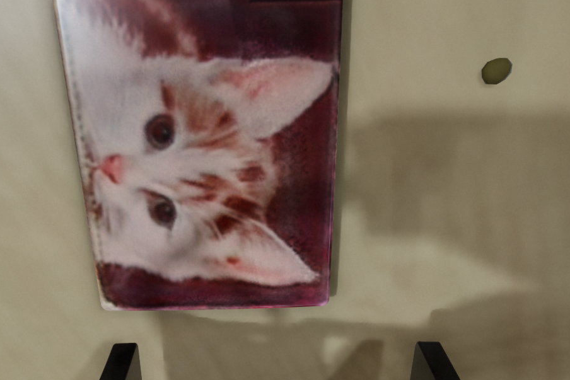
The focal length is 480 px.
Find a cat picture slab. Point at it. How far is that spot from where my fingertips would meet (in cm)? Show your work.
Where the fingertips would meet: at (274, 338), depth: about 16.4 cm
Cat picture slab: at (234, 82), depth: about 13.0 cm
Ahead = object depth - fingertip depth = 13.0 - 16.4 = -3.4 cm
Right of the fingertips: about -1.2 cm
Down from the fingertips: about -7.9 cm
Distance = sqrt(ahead^2 + right^2 + down^2) = sqrt((-3.4)^2 + (-1.2)^2 + (-7.9)^2) = 8.7 cm
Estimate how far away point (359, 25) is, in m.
0.133
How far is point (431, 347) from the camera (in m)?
0.144
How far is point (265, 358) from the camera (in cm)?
17.4
